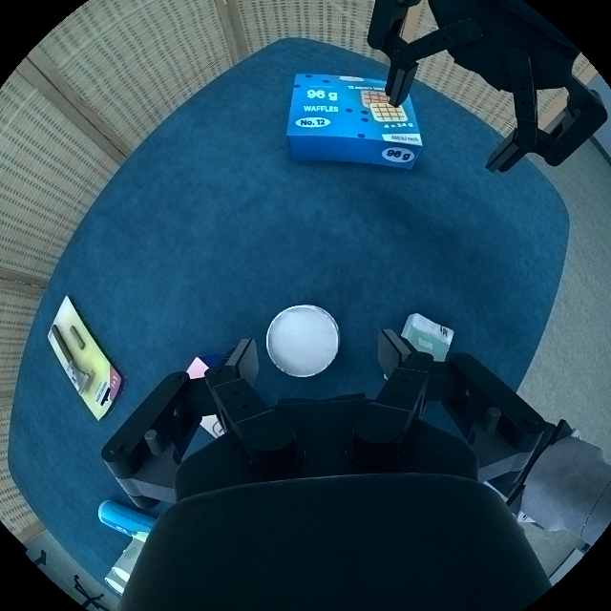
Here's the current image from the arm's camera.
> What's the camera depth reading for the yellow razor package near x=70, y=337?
About 27.8 centimeters
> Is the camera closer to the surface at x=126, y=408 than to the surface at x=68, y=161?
Yes
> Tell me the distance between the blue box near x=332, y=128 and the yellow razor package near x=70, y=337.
About 46.9 centimeters
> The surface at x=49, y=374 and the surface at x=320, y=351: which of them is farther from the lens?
The surface at x=49, y=374
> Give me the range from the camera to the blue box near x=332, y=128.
About 24.9 centimeters
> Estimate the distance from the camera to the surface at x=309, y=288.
About 28.0 centimeters
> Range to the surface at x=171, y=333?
About 28.0 centimeters
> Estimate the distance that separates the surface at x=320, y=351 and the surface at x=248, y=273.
About 14.1 centimeters
